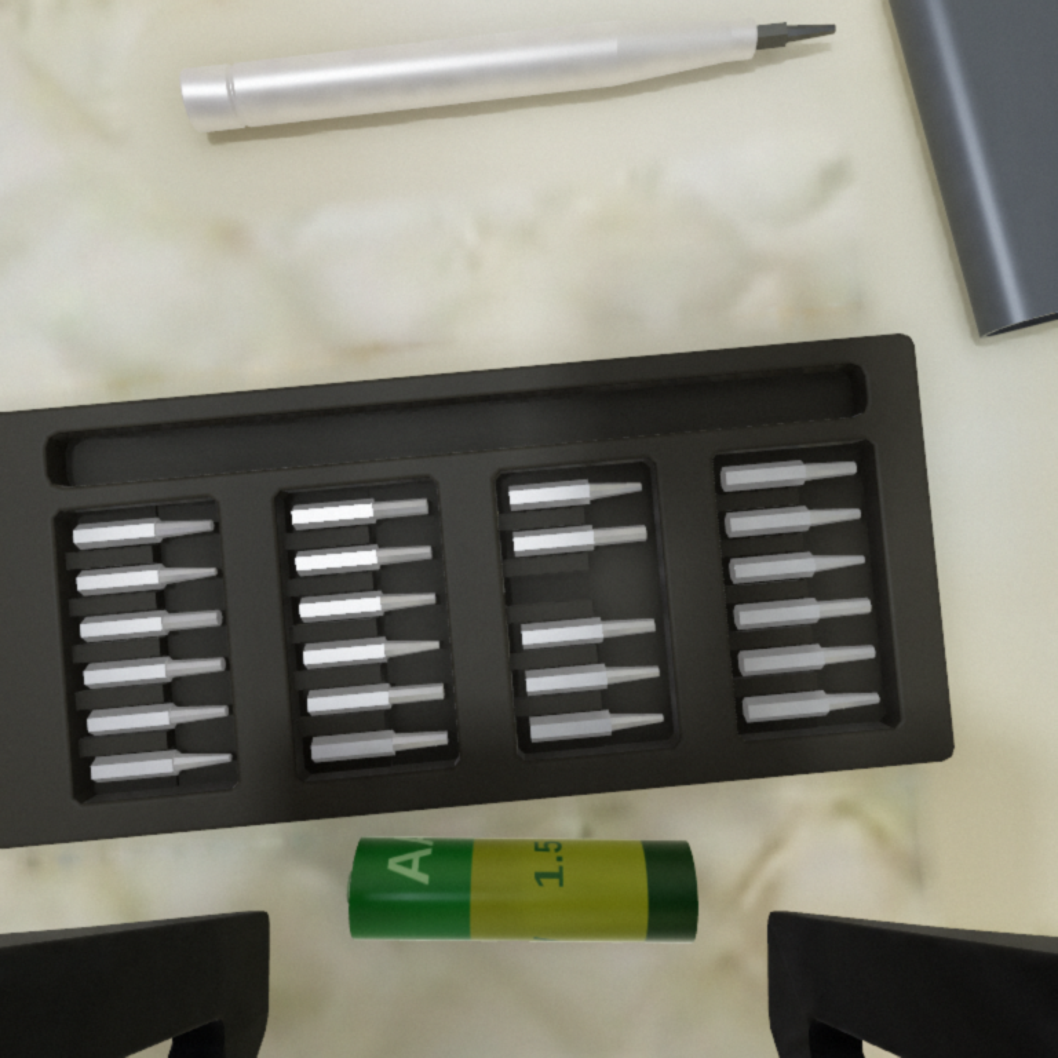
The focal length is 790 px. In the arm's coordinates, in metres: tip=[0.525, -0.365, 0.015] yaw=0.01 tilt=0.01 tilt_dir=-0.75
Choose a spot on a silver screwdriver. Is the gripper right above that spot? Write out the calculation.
Silver screwdriver: pixel (317, 77)
Going straight down, the gripper lands at: (518, 926)
Offset right in the picture ≈ -0.031 m
Offset up in the picture ≈ 0.123 m
Picture right, in the arm's axes = (cos(yaw), sin(yaw)) = (cos(0.01), sin(0.01)) = (1.000, 0.010)
Picture up, in the arm's axes = (-sin(yaw), cos(yaw)) = (-0.010, 1.000)
Move = offset right · picture right + offset up · picture up = -0.031 · (1.000, 0.010) + 0.123 · (-0.010, 1.000) = (-0.032, 0.123) m
New position = tip + move = (0.525, -0.365) + (-0.032, 0.123) = (0.493, -0.242) m
Distance to move = √((-0.032)² + 0.123²) = 0.127 m
Lined up (within 0.02 m)? 0.127 ≥ 0.02, so no
